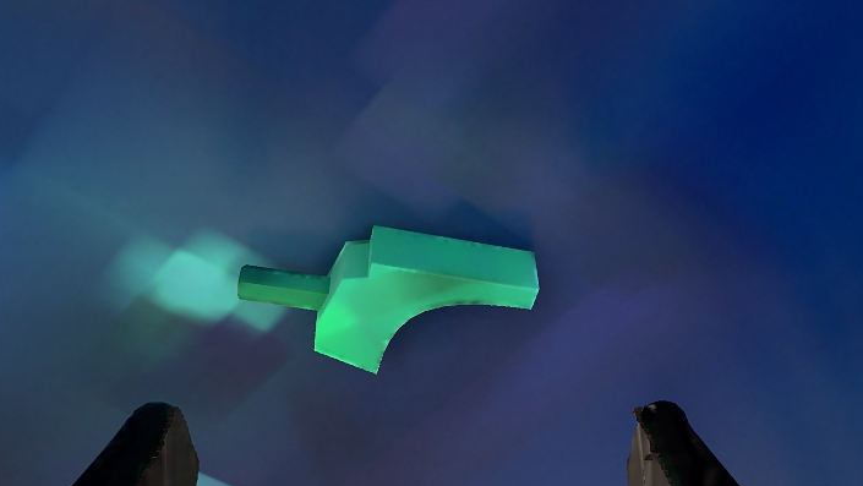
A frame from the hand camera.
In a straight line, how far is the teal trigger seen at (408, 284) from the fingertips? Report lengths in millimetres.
about 22 millimetres
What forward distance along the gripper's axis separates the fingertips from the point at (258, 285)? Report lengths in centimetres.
about 2.3 centimetres
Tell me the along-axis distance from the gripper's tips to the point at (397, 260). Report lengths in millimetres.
about 22 millimetres
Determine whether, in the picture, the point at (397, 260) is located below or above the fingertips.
above
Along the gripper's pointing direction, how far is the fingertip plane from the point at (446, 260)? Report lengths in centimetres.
about 2.4 centimetres
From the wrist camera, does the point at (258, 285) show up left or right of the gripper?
left
